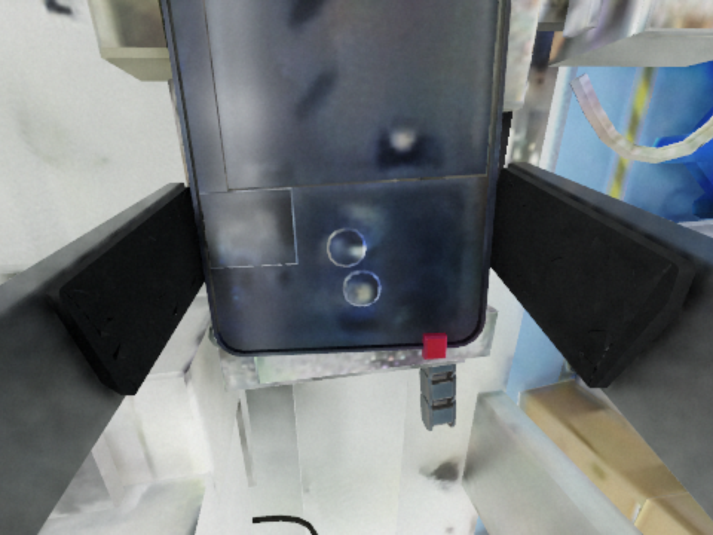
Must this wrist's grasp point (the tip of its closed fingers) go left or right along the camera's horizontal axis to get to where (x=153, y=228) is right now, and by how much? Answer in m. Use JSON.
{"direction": "left", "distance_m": 0.036}

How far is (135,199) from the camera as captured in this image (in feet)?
0.516

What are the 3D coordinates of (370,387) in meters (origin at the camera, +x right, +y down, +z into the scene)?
(0.007, 0.091, 0.224)

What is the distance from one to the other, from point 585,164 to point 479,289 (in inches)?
52.24

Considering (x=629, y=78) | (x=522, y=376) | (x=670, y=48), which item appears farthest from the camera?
(x=522, y=376)

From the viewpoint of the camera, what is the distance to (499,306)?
251mm

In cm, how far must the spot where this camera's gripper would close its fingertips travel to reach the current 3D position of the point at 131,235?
4.8

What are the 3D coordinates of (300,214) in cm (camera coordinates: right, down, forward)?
(-1.5, -1.3, 7.2)

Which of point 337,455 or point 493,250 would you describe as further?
point 337,455

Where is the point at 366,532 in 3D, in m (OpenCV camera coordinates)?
(0.005, 0.255, 0.283)

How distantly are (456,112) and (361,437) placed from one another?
0.801 ft

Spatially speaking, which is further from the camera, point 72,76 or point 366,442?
point 366,442

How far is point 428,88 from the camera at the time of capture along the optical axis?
2.67 inches

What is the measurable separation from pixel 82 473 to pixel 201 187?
98 mm

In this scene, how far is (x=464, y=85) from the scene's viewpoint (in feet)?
0.225

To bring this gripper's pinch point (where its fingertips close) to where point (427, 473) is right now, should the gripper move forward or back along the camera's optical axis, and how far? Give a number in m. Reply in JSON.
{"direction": "forward", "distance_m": 0.222}

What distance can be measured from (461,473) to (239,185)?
1.183ft

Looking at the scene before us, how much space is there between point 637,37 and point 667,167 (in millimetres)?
1563

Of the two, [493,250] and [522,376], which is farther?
[522,376]

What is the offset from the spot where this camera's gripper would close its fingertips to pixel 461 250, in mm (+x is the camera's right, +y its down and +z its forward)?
(31, 8, 0)

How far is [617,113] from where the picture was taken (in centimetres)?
108.6

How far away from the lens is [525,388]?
4.652ft

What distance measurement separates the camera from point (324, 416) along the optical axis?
0.733 ft

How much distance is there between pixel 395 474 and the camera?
265 mm

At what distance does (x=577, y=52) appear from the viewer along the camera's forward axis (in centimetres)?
9.3

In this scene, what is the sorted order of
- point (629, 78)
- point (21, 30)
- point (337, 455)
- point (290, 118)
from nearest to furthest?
point (290, 118), point (21, 30), point (337, 455), point (629, 78)
